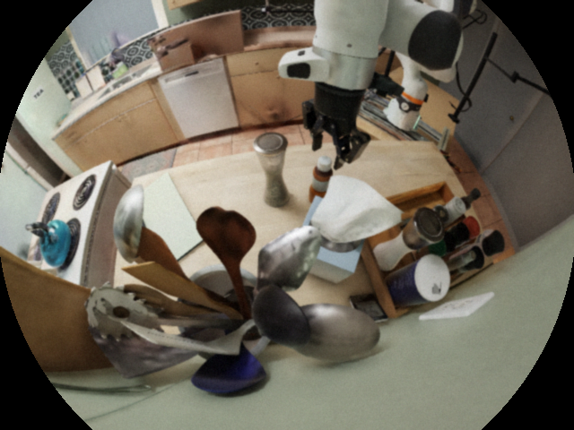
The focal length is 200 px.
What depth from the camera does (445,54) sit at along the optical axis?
129 millimetres

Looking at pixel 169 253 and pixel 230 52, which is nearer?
pixel 169 253

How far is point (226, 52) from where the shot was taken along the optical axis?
3.788 ft

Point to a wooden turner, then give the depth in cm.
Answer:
(195, 295), 19.8 cm

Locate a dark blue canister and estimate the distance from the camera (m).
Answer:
(433,275), 0.270 m

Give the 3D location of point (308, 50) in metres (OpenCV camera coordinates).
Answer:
(0.030, -0.225, 0.207)

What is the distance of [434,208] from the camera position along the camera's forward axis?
1.291 feet

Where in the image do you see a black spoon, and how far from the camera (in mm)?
(271, 319), 150 mm

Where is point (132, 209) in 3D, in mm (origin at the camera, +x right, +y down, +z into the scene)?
(-159, -6, 163)

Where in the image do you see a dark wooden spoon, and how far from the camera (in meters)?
(224, 240), 0.219 meters

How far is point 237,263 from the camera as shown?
230 mm

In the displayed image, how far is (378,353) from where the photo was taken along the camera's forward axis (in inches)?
6.44

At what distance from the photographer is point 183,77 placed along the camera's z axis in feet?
4.085

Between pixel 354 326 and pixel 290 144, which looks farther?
pixel 290 144

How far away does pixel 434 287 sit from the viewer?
26.0cm

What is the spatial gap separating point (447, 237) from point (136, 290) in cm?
55.2

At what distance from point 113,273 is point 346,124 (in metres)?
0.950

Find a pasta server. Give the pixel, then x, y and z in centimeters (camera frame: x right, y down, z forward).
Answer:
[104, 303], at (-18.4, 8.9, 12.7)

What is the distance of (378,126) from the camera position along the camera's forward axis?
79.7 centimetres

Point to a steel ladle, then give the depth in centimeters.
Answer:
(126, 214), 16.1 centimeters

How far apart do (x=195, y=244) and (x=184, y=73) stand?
1.594 m

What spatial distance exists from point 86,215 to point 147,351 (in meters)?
0.761
